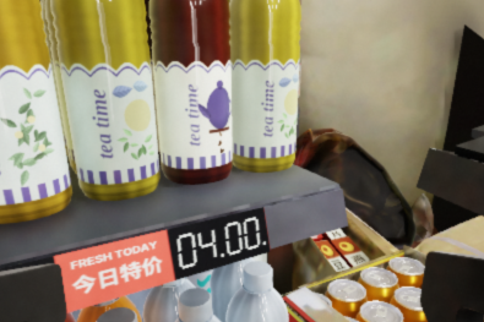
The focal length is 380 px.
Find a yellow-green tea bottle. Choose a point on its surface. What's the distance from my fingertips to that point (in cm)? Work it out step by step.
Where the fingertips would meet: pixel (243, 283), depth: about 9.0 cm
Yellow-green tea bottle: pixel (104, 129), depth: about 25.0 cm
Ahead = object depth - fingertip depth = 25.0 - 9.0 = 16.0 cm
Right of the fingertips: about -9.2 cm
Down from the fingertips: about -6.0 cm
Total distance = sqrt(ahead^2 + right^2 + down^2) = sqrt(16.0^2 + (-9.2)^2 + (-6.0)^2) = 19.4 cm
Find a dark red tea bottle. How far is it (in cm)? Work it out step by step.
Position in the image: (190, 76)
Edge pixels: (153, 67), (231, 65)
Size in the image = sqrt((231 - 153)^2 + (67 - 65)^2) = 78 px
Physical size: about 5.9 cm
Depth = focal length * physical size / size in the image = 380 * 5.9 / 78 = 28.7 cm
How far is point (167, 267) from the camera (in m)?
0.229
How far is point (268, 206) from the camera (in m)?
0.268
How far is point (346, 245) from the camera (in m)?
0.773
